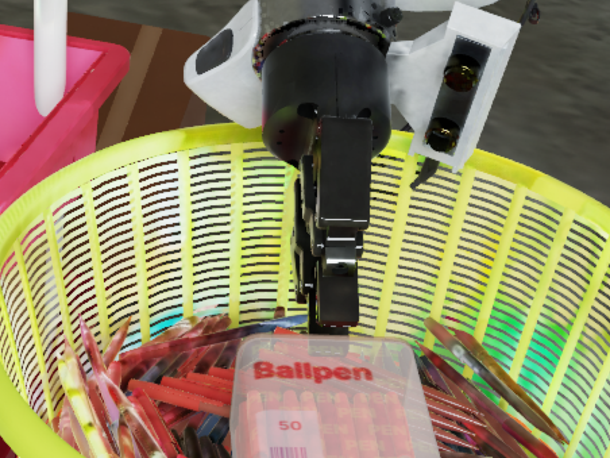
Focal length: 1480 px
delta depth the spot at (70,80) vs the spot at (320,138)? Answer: ~446 mm
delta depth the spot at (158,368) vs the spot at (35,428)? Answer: ~233 mm
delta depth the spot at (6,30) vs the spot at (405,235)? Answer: ~244 mm
